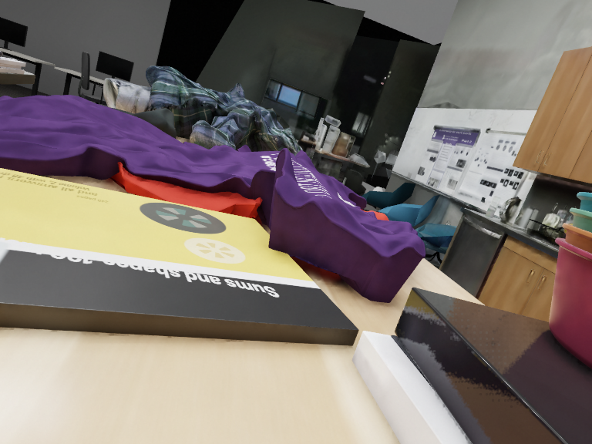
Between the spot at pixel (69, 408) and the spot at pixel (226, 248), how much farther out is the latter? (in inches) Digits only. 5.9
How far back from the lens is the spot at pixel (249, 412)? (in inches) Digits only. 5.7
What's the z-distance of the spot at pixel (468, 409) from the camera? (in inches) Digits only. 5.6
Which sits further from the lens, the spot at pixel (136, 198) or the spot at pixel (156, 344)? spot at pixel (136, 198)
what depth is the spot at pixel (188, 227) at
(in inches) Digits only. 11.5
